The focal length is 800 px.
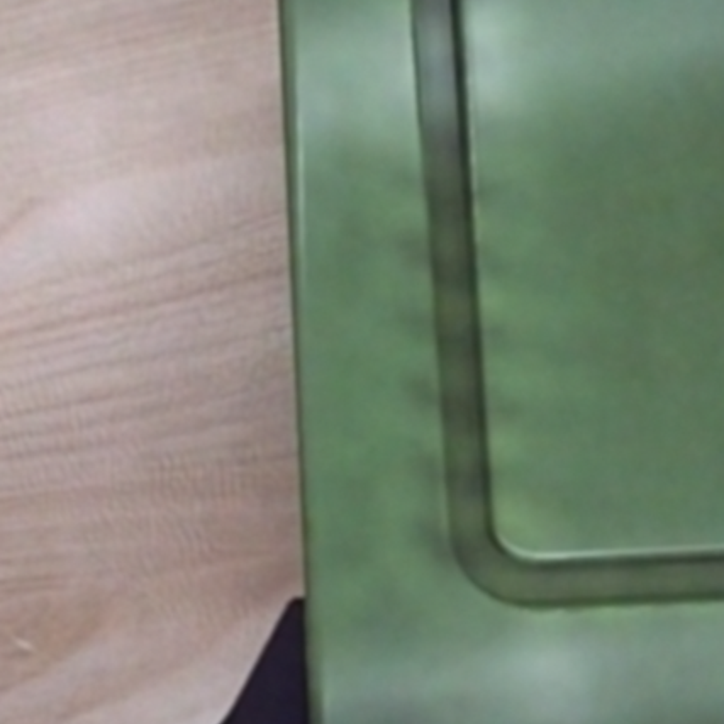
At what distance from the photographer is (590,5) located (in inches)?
2.69

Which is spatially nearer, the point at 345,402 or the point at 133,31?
the point at 345,402

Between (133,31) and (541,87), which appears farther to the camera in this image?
(133,31)

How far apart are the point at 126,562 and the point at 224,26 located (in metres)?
0.132

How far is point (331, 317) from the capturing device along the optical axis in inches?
2.54

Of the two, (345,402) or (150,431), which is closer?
(345,402)

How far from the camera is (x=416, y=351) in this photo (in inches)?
2.54

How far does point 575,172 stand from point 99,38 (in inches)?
6.62

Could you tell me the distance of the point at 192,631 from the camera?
185 mm

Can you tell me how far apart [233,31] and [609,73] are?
15.4 cm

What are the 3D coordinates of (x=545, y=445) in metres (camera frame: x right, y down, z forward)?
(0.014, 0.007, 0.064)

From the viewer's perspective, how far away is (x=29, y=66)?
0.198m

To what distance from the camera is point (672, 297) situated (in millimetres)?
66

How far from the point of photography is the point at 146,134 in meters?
0.197

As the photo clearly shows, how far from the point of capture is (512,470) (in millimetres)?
64

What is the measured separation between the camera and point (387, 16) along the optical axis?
0.221ft

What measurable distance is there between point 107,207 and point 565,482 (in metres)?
0.160

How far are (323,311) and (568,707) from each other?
3.7cm

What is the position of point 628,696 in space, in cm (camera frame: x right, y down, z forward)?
(2.1, 2.6, 6.2)

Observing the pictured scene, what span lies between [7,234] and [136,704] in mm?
120

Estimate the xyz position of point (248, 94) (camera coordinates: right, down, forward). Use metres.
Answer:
(-0.028, -0.064, 0.200)
